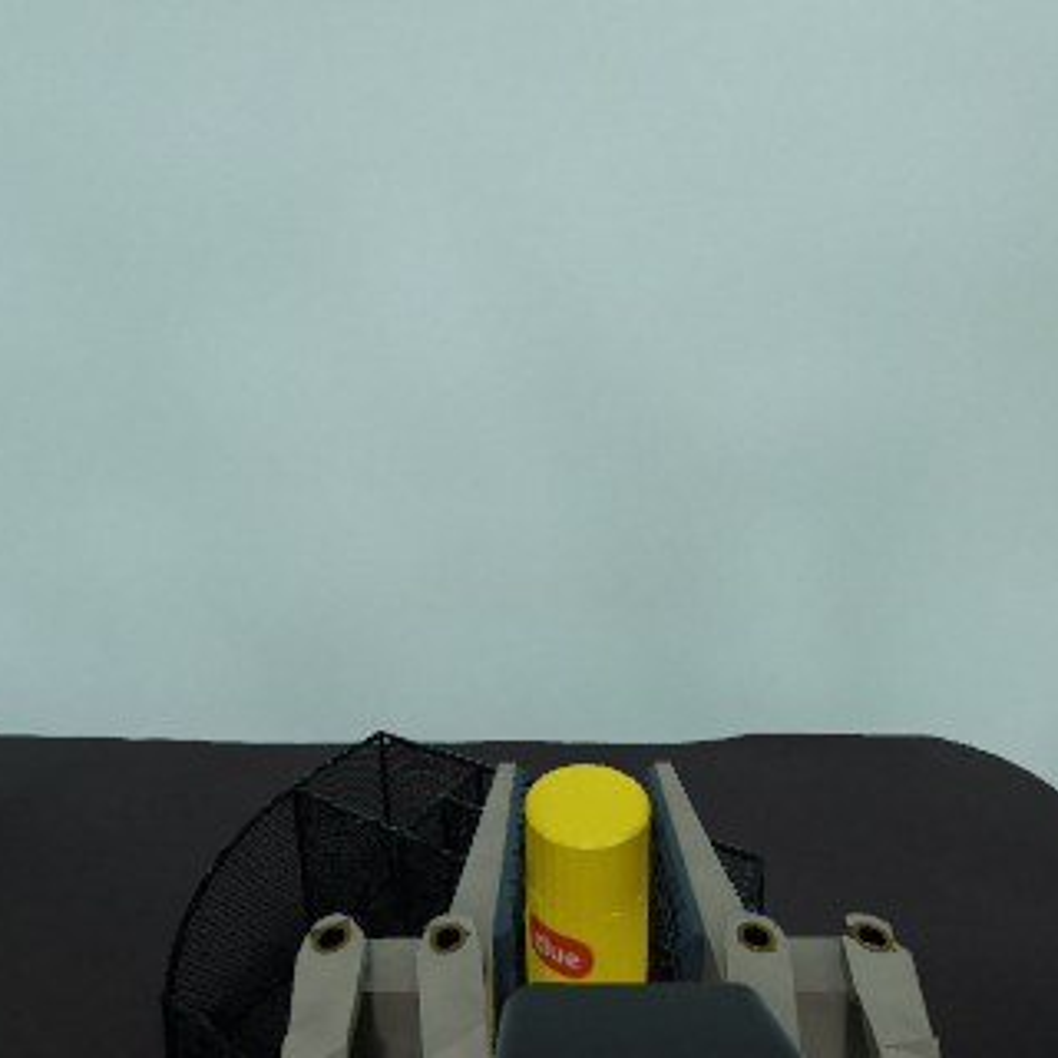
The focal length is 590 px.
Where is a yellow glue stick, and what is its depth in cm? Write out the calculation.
Pixel: (567, 900)
Opposite edges: (525, 872), (648, 872)
Apparent span = 648 - 525 = 123 px
Physical span: about 2.9 cm
Depth = focal length * physical span / apparent span = 590 * 2.9 / 123 = 13.9 cm
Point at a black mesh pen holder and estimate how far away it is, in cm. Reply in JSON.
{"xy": [444, 801], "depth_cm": 28.9}
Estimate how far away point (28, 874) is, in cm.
38.4
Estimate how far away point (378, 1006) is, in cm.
9.0
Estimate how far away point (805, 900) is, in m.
0.35
